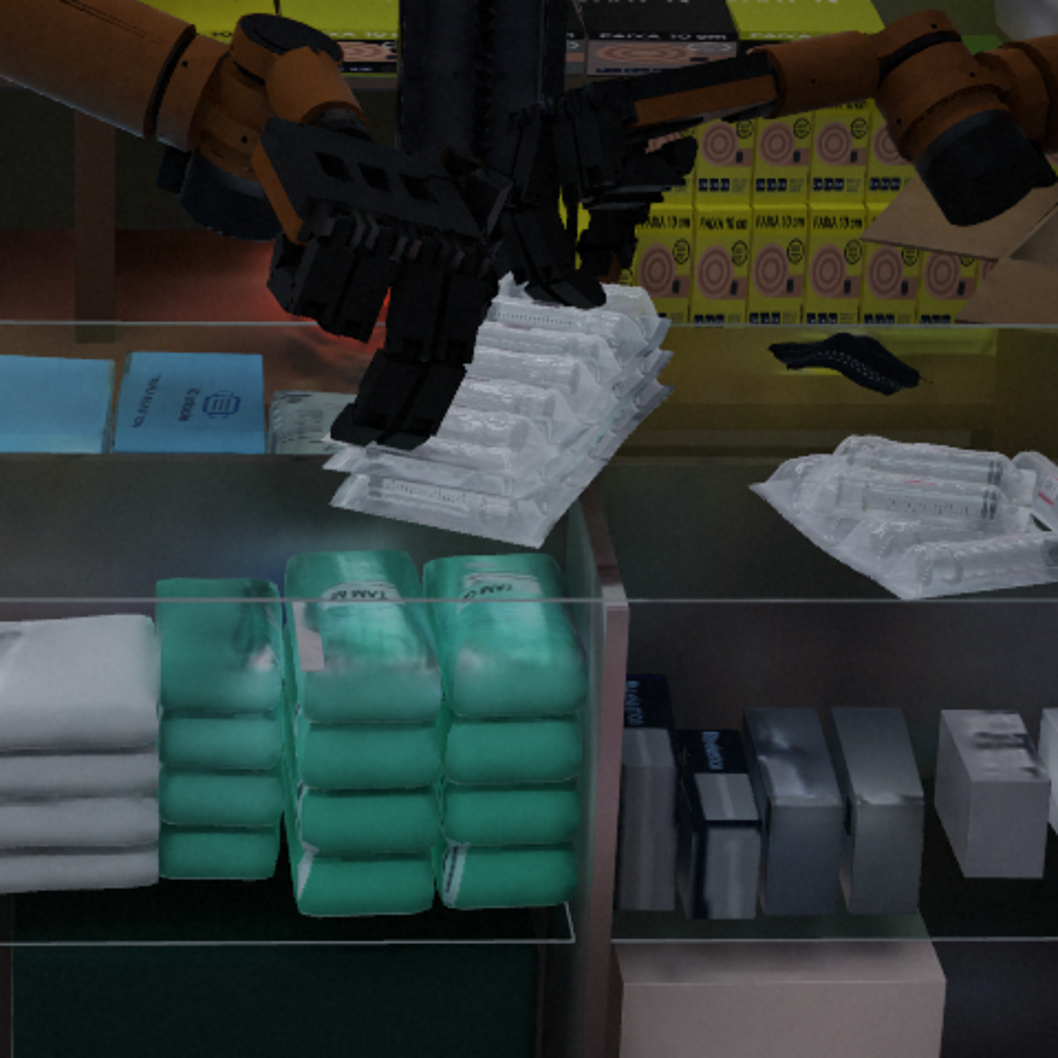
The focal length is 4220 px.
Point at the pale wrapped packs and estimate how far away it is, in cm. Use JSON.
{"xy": [18, 748], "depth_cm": 270.1}
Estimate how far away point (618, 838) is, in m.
2.730
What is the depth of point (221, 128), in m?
2.870
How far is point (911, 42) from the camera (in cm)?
298.4
